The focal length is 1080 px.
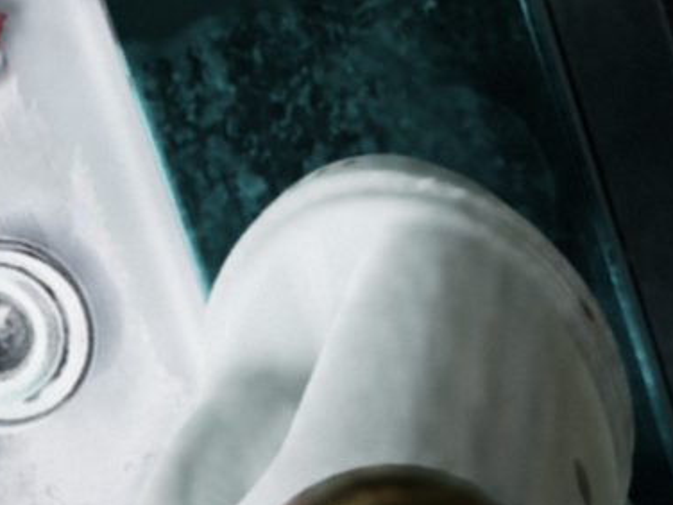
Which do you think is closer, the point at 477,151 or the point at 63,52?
the point at 477,151

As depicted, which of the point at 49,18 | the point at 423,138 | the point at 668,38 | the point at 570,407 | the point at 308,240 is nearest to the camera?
the point at 570,407

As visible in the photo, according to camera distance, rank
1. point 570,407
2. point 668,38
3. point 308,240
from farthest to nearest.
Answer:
point 668,38
point 308,240
point 570,407

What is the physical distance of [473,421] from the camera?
11.2 centimetres

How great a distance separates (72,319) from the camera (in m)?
0.559

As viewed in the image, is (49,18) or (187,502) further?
(49,18)

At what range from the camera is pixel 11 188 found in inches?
21.46

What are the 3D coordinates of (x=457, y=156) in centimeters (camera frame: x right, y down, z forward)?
(4.3, -3.4, 38.3)

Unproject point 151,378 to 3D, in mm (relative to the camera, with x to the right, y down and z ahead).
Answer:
(-94, 64, 555)

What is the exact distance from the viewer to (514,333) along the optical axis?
0.442 feet

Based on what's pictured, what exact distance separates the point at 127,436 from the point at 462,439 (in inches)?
18.69

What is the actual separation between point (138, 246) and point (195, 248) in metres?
0.161

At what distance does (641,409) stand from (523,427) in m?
0.295

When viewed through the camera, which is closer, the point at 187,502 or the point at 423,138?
the point at 187,502

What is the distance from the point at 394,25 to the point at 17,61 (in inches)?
9.33

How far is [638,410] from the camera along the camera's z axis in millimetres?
395

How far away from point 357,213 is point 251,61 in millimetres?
205

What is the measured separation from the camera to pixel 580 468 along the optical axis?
127 millimetres

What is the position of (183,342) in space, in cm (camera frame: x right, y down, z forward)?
(-7.7, 4.5, 55.0)

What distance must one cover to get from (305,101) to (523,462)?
0.283 m

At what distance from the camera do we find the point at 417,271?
0.476 ft

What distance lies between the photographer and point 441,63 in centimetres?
37.9

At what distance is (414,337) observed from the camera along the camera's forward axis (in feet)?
0.417
